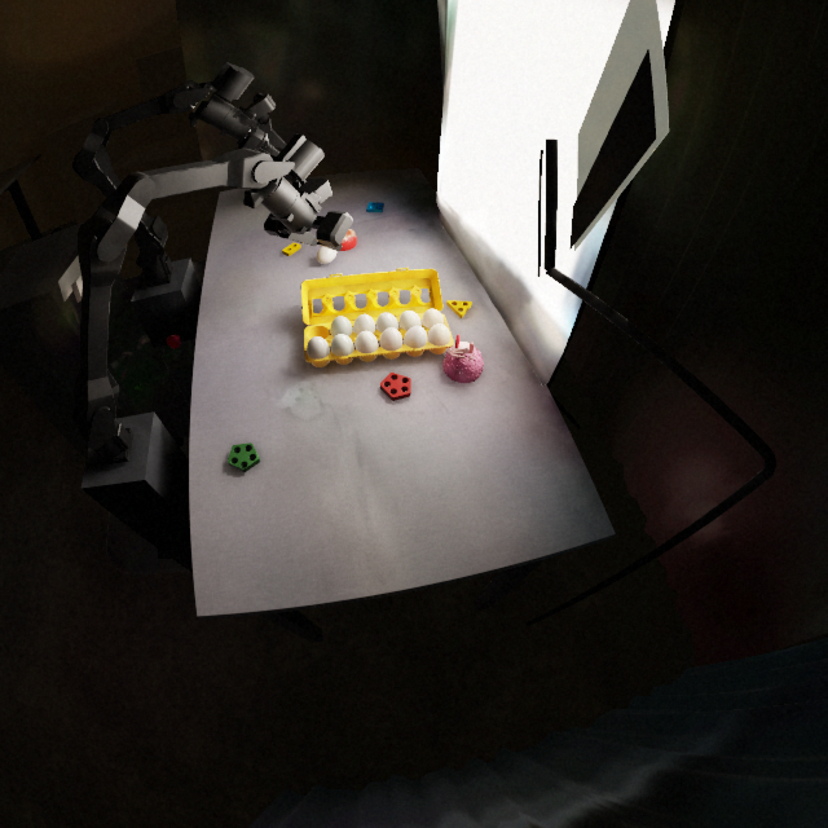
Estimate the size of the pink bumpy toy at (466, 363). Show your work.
Physical size ≈ 7.3 cm
Opposite edges: (447, 351), (481, 373)
Size in pixels = √((481 - 447)² + (373 - 351)²) = 40 px
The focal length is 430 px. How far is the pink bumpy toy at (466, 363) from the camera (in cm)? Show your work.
Distance = focal length · physical size / size in pixels = 430 · 7.3 / 40 = 78.5 cm
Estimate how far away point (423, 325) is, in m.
0.790
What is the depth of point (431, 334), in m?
0.753
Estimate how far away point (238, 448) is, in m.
0.645
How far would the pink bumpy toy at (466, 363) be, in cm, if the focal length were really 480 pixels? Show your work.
Distance = focal length · physical size / size in pixels = 480 · 7.3 / 40 = 87.6 cm
